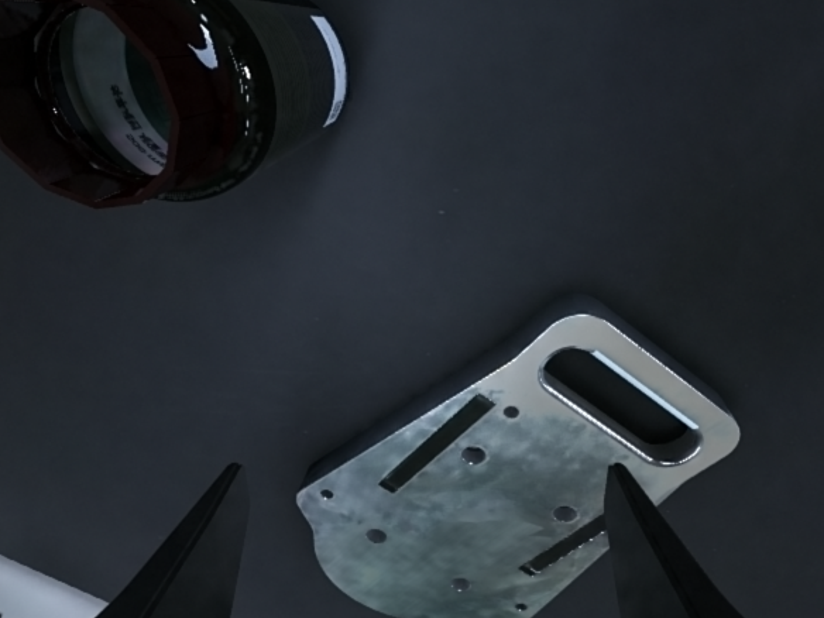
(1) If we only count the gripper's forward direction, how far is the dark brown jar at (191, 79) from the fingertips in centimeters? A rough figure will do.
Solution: Around 4 cm.
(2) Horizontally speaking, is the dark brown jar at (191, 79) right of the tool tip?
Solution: No.
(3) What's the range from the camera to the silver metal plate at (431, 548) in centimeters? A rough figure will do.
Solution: Around 30 cm.
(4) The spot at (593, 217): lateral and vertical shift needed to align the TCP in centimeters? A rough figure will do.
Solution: 7 cm right and 3 cm up.
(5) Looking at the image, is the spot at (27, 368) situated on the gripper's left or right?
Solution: Left.
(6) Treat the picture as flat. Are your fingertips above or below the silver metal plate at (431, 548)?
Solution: Above.
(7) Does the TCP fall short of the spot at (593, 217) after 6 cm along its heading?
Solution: Yes.
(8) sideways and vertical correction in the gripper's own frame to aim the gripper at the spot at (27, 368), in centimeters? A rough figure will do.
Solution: 26 cm left and 8 cm down.
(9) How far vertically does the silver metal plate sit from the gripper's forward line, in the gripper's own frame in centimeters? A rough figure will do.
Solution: 20 cm down.
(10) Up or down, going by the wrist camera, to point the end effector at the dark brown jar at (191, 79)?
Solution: Up.
